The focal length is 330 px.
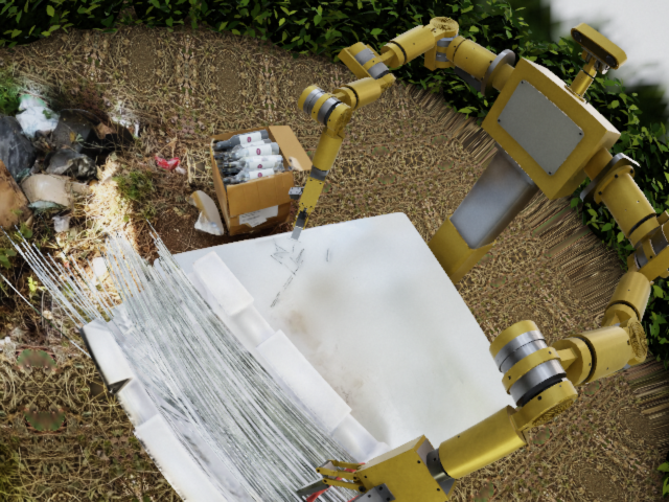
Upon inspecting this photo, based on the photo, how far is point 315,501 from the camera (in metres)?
0.42

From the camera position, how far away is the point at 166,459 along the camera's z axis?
1.347 feet

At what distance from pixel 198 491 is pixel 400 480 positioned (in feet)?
1.05

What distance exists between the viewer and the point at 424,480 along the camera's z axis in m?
0.30

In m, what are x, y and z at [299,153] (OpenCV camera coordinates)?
(-0.183, -0.510, 1.670)

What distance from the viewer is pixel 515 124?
76.3 centimetres

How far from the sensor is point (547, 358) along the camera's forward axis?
10.62 inches

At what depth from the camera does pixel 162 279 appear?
592 mm

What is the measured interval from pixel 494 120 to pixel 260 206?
1.12m

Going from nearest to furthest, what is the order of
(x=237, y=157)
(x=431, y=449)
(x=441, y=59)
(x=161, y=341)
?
(x=431, y=449), (x=161, y=341), (x=441, y=59), (x=237, y=157)

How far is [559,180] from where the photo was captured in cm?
69.5

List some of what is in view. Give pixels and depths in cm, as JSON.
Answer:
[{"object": "curved flattened debris", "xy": [210, 225], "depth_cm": 171.7}]

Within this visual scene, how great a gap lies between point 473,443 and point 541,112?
786 millimetres

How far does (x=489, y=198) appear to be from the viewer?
3.041 feet

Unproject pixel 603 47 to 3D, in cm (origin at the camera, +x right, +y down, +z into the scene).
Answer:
(62.4, -47.2, 48.2)

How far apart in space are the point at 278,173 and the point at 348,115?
961 millimetres

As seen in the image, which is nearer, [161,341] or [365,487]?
[365,487]

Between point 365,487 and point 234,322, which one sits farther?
point 234,322
